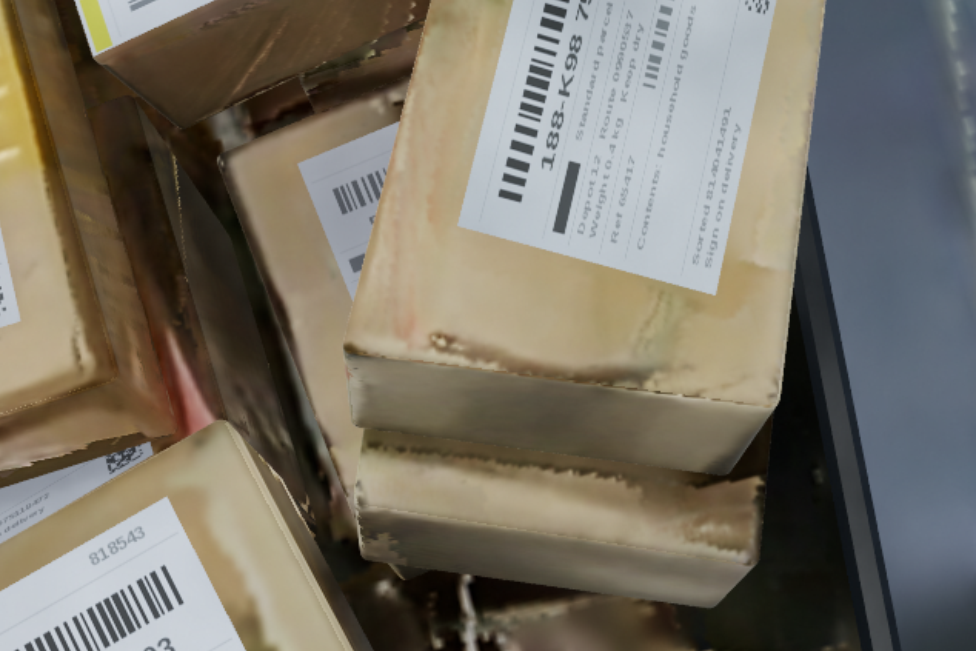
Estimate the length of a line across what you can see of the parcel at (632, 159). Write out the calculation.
True span ≈ 10.3 cm
Opposite edges: (397, 129), (804, 182)
Span in pixels = √((804 - 397)² + (182 - 129)²) = 410 px
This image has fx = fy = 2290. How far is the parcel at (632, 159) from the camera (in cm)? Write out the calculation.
Distance = focal length × true span / span in pixels = 2290 × 10.3 / 410 = 57.5 cm
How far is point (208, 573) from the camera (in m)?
0.59
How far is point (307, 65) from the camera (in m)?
0.75
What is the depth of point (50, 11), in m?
0.74
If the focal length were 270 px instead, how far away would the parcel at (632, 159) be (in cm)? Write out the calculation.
Distance = focal length × true span / span in pixels = 270 × 10.3 / 410 = 6.8 cm
